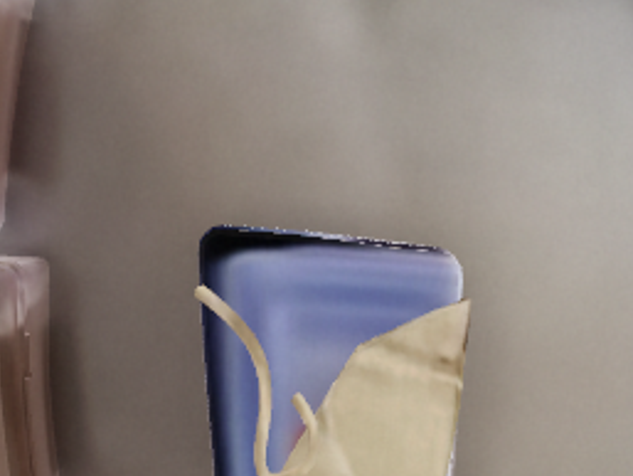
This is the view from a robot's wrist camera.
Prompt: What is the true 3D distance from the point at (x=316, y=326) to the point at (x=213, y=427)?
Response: about 3.9 cm

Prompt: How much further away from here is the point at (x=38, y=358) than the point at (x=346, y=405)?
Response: about 3.8 cm

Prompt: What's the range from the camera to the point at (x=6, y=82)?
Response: about 17.7 cm

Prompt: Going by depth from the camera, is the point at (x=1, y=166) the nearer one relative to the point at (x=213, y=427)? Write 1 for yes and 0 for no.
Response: 0

